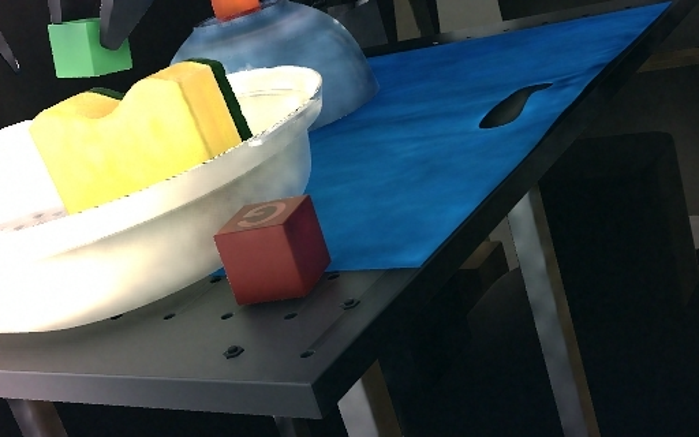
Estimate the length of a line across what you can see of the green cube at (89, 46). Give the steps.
True span ≈ 3.0 cm
Edges: (85, 19), (95, 76)
Span in the image = √((95 − 85)² + (76 − 19)²) = 58 px
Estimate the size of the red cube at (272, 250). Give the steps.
True span ≈ 4.0 cm
Edges: (224, 266), (323, 235)
Span in the image = √((323 − 224)² + (266 − 235)²) = 104 px
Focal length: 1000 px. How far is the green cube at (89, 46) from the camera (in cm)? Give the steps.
Distance = focal length × true span ÷ span in the image = 1000 × 3.0 ÷ 58 = 51.7 cm
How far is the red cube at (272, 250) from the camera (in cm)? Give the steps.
Distance = focal length × true span ÷ span in the image = 1000 × 4.0 ÷ 104 = 38.5 cm
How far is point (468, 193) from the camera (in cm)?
41.6
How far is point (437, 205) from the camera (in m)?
0.41
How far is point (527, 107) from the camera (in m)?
0.50
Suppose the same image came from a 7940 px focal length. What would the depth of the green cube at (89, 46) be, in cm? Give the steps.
Distance = focal length × true span ÷ span in the image = 7940 × 3.0 ÷ 58 = 410.7 cm
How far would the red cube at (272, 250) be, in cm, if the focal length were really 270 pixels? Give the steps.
Distance = focal length × true span ÷ span in the image = 270 × 4.0 ÷ 104 = 10.4 cm
